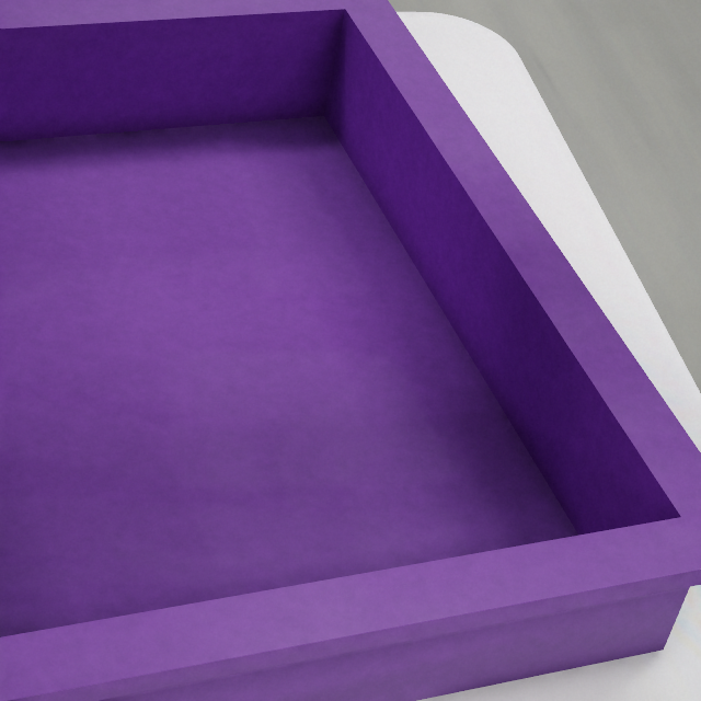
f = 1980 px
The estimated depth of the spot at pixel (464,448) from the camera is 28.5 in.
Of the spot at pixel (112,417) and the spot at pixel (336,127), the lower depth value goes to the spot at pixel (112,417).
The distance between the lens and the spot at pixel (187,163) is 32.6 in.
